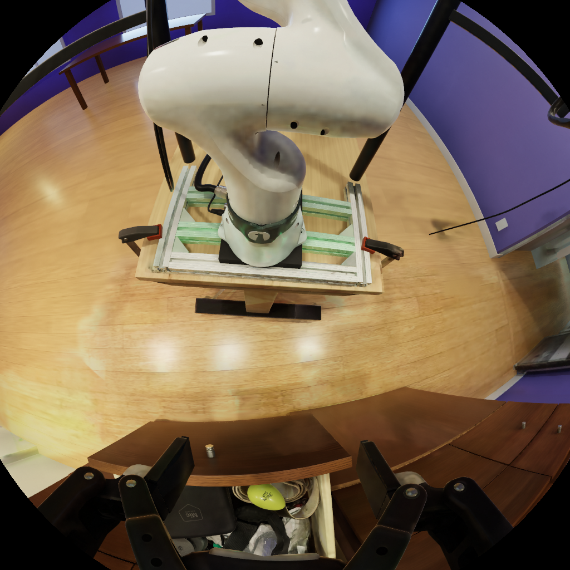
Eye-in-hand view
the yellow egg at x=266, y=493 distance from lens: 8 inches
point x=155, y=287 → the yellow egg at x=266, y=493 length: 48 inches
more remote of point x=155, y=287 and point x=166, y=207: point x=155, y=287
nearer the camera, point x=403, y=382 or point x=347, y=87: point x=347, y=87
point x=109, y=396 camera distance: 37 inches
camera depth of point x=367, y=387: 45 inches
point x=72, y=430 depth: 32 inches
